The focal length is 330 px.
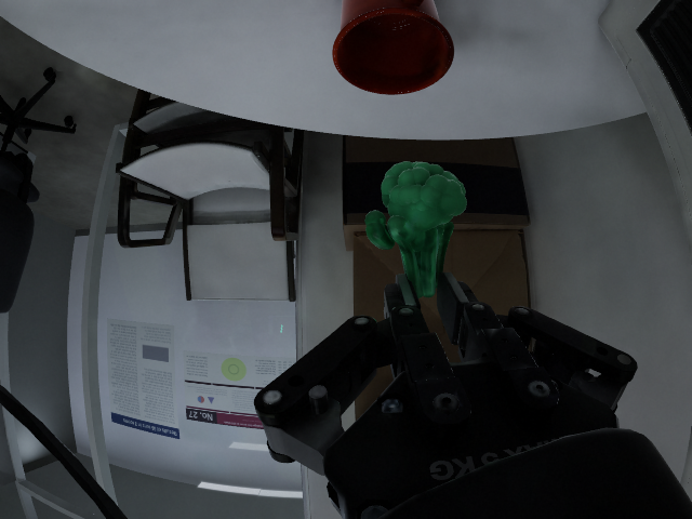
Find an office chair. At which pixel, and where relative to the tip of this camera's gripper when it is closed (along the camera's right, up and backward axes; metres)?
(14, 235), offset (-1.396, 0.117, -0.665)

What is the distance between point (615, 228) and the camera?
1.722 feet

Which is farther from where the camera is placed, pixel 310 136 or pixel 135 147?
pixel 310 136

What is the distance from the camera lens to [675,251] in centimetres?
36.3

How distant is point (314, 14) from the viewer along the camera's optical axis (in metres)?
0.239

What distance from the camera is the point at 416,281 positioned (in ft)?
0.511

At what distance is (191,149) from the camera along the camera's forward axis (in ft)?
2.569

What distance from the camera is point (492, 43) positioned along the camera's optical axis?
262 mm

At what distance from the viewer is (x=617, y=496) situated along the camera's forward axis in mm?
24

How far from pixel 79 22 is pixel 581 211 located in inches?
37.70

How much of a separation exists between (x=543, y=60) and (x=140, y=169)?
0.970m

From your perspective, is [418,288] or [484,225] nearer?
[418,288]

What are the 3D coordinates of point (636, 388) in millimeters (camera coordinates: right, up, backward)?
(581, -259, -431)

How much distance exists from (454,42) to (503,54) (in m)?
0.059

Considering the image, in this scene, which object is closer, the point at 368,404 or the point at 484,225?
the point at 368,404

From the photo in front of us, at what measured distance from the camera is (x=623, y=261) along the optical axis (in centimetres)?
50.4

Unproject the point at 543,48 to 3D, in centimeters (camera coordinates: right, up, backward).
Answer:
(21.2, 22.7, -25.3)

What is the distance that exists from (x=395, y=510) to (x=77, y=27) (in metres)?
0.412
